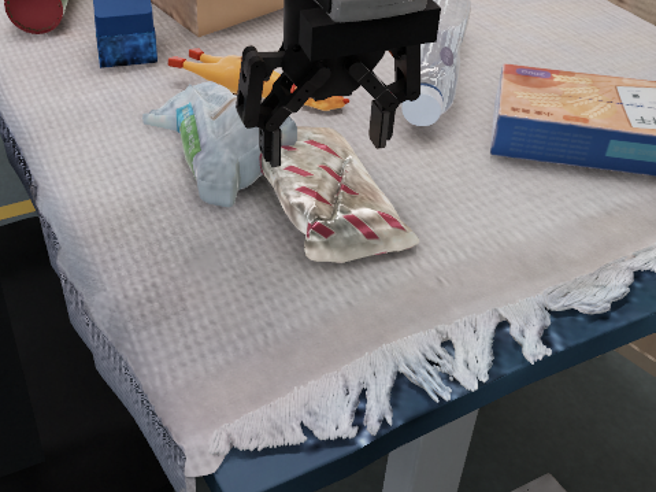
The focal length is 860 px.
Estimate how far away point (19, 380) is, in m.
0.962
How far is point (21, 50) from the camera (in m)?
0.980
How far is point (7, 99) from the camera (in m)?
0.897
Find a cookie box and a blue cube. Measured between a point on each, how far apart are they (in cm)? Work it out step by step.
Cookie box: at (548, 100), depth: about 78.7 cm
Blue cube: at (121, 41), depth: about 92.6 cm
Offset in the image plane: about 41.4 cm
Depth offset = 92.6 - 78.7 = 13.9 cm
Straight-line distance = sqrt(offset in the image plane^2 + depth offset^2) = sqrt(41.4^2 + 13.9^2) = 43.7 cm
